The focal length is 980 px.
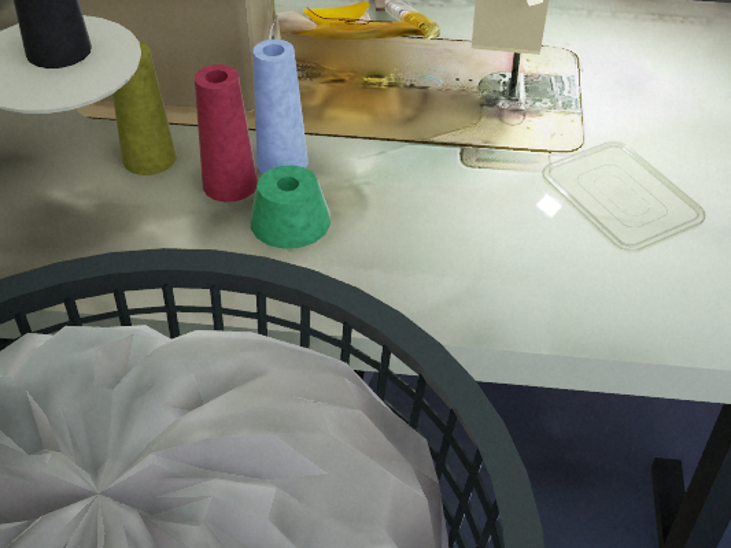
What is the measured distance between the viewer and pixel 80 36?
2.144 feet

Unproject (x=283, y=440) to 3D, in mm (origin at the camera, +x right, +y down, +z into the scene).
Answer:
(-40, 81, 476)

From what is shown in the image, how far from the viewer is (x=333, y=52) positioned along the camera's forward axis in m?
0.995

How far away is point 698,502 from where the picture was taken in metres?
1.230

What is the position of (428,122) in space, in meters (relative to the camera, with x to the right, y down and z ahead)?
(0.059, -0.141, 0.912)

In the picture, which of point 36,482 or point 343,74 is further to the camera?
point 343,74

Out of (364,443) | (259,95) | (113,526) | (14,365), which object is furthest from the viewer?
(259,95)

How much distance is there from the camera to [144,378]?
1.657 feet

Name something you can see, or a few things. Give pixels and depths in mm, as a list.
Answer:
- thread stand (7, 59): 664 mm
- light blue thread cone (276, 74): 787 mm
- laundry basket (95, 402): 487 mm
- black thread cone (58, 25): 637 mm
- olive green thread cone (132, 107): 813 mm
- crimson thread cone (221, 121): 780 mm

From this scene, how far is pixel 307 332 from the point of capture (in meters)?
0.645

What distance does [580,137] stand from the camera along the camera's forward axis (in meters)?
0.896

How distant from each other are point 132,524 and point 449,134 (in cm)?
55.1

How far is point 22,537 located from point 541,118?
2.080 ft

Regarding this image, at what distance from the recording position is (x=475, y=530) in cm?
57.1

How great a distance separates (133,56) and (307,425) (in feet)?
1.021

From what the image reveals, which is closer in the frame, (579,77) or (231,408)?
(231,408)

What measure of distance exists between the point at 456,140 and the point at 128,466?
20.12 inches

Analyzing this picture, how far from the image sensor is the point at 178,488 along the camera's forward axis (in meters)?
0.458
